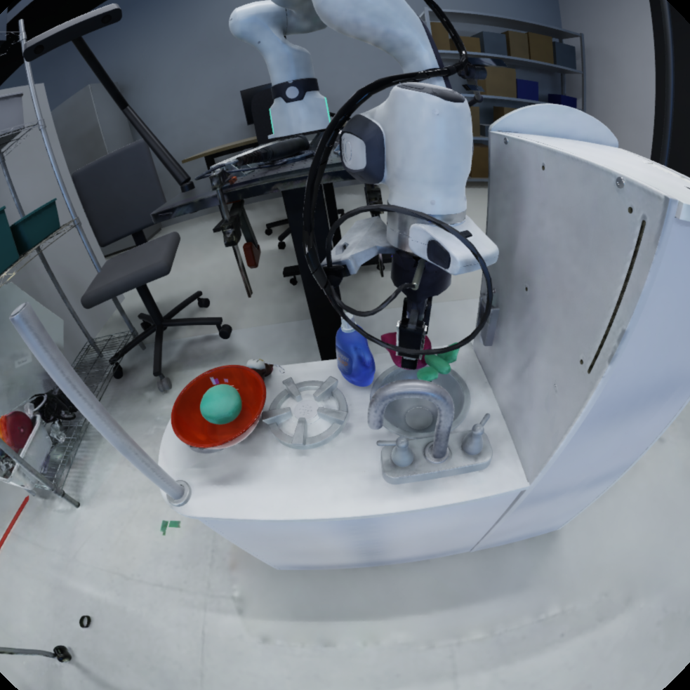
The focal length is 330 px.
Operator: What's the camera depth reading for the grey tap spout at (414, 385)? Answer in centimeters. Return JSON.
Robot: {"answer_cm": 32.4}
Operator: I want the one farther from the camera, the blue detergent bottle at (360, 363) or the tap knob at (404, 458). Return JSON.
Robot: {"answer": "blue detergent bottle"}
Operator: Need depth of the green round toy at (225, 401) from the camera. Answer in centimeters. Return JSON.
Robot: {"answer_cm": 45.6}
Operator: I'd like to know the distance between the tap knob at (404, 458) and the grey tap spout at (414, 385). Answer in centimeters. Return JSON.
Robot: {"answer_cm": 12.6}
Operator: Which is nearer to us in this shot, pixel (290, 388) or pixel (589, 306)? Return JSON.
Robot: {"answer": "pixel (589, 306)"}
